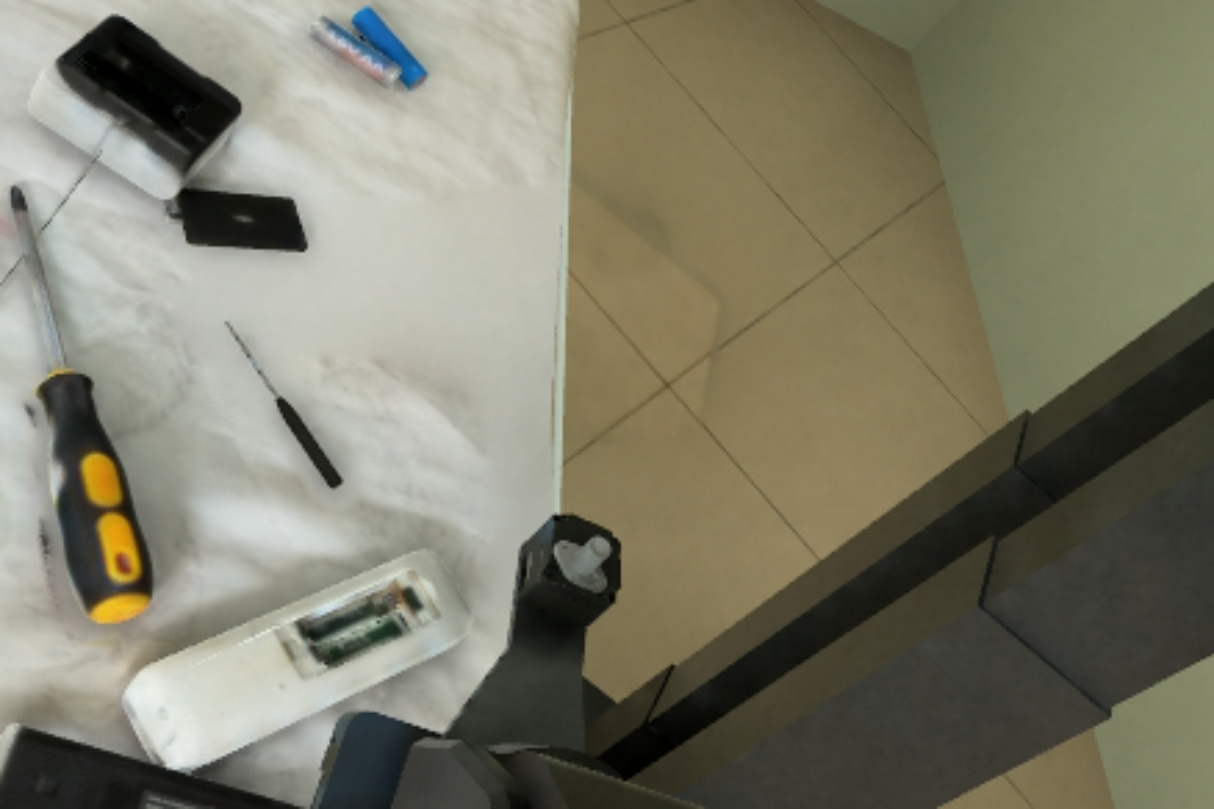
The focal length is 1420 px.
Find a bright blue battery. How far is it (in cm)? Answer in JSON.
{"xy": [372, 23], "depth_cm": 76.2}
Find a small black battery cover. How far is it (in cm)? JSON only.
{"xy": [203, 217], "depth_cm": 63.3}
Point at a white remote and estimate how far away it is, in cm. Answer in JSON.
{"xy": [408, 613], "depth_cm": 56.7}
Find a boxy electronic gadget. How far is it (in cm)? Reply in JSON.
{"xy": [142, 112], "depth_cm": 63.1}
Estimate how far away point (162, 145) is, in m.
0.609
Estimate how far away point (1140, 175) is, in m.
2.334
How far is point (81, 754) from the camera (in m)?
0.469
